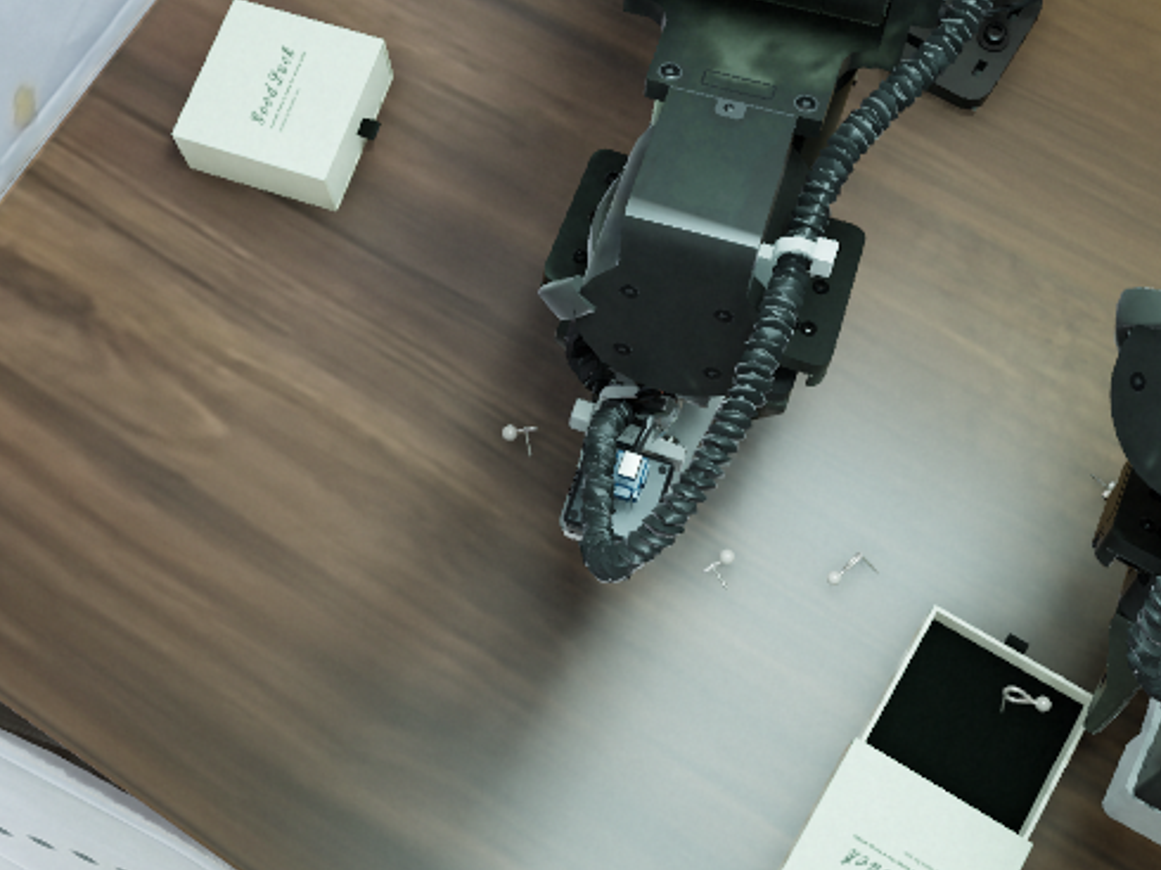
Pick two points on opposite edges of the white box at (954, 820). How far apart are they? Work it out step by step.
Real size ≈ 8.0 cm
Opposite edges: (839, 756), (1025, 860)
Size in pixels = √((1025 − 839)² + (860 − 756)²) = 213 px
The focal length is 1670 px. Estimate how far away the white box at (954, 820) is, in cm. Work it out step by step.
Distance from the camera = focal length × real size ÷ size in pixels = 1670 × 8.0 ÷ 213 = 62.7 cm
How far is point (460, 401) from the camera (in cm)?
76.1
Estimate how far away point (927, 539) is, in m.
0.725
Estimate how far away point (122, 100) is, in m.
0.827
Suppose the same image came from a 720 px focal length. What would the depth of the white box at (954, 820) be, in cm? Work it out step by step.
Distance from the camera = focal length × real size ÷ size in pixels = 720 × 8.0 ÷ 213 = 27.0 cm
